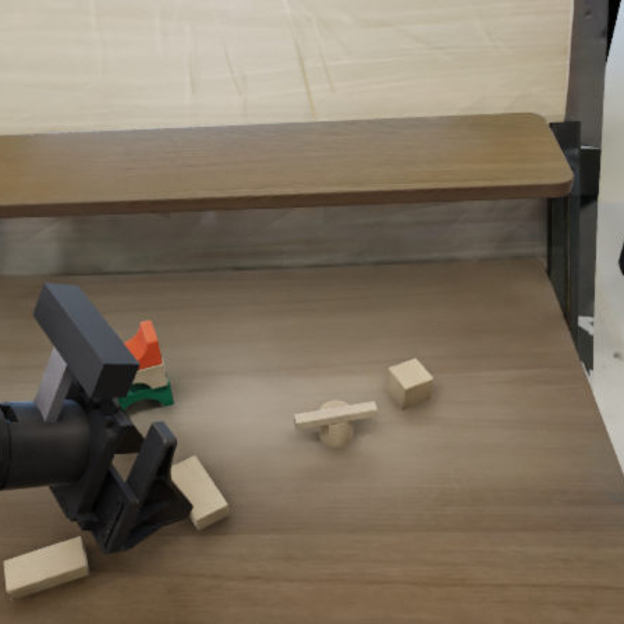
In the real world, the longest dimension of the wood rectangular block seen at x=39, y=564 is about 6.1 centimetres.
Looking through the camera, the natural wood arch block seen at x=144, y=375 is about 70.3 centimetres away.
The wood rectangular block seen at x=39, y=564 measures 3.1 centimetres across.
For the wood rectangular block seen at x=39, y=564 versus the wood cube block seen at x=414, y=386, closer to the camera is the wood rectangular block.
